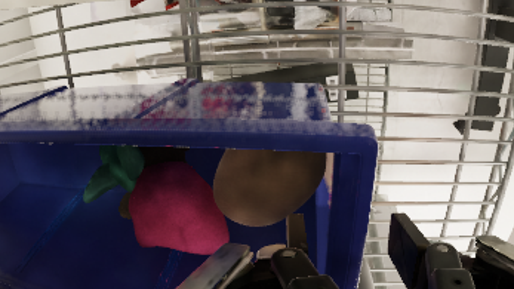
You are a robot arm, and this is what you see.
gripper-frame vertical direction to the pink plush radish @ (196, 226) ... Down
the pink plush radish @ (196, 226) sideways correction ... 8.6 centimeters to the left
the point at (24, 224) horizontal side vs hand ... Left
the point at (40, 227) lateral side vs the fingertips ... Left
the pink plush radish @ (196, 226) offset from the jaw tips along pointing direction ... 5.6 centimeters
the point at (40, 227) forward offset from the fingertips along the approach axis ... 8.5 centimeters
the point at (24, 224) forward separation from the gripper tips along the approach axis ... 8.7 centimeters
